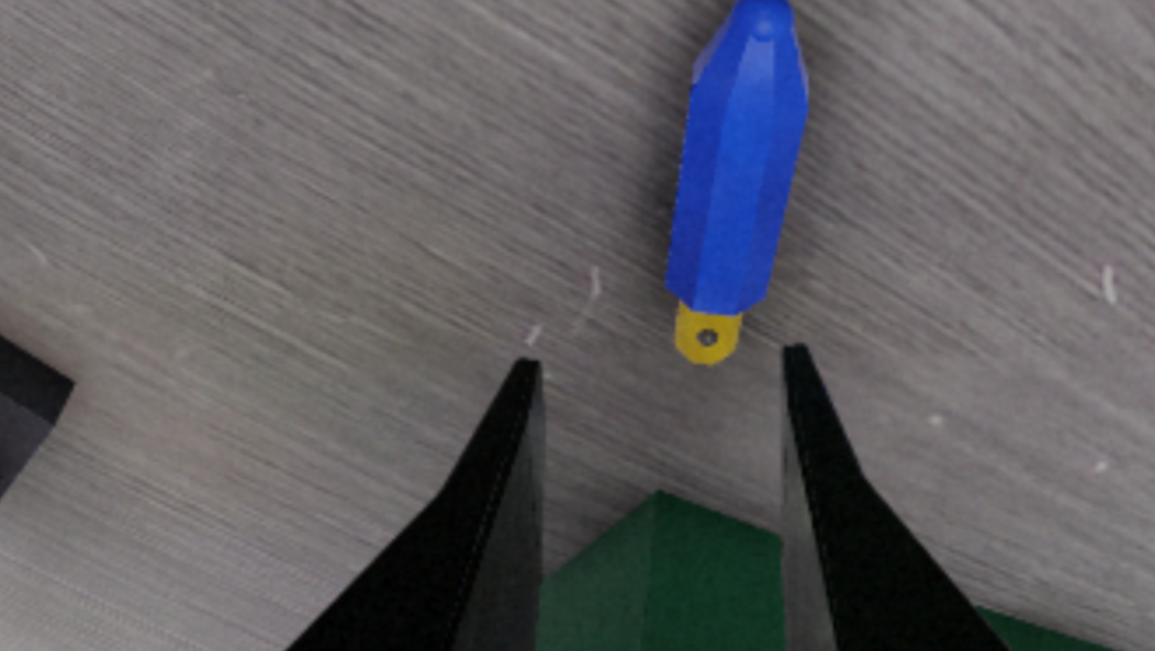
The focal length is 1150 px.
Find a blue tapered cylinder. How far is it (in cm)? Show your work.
Location: (726, 169)
Opposite edges: (679, 169), (790, 184)
Apparent span = sqrt((790 - 679)**2 + (184 - 169)**2) = 112 px
Physical span ~ 1.7 cm
Depth = focal length * physical span / apparent span = 1150 * 1.7 / 112 = 17.5 cm
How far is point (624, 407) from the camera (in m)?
0.237
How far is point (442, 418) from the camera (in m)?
0.245
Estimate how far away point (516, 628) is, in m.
0.122
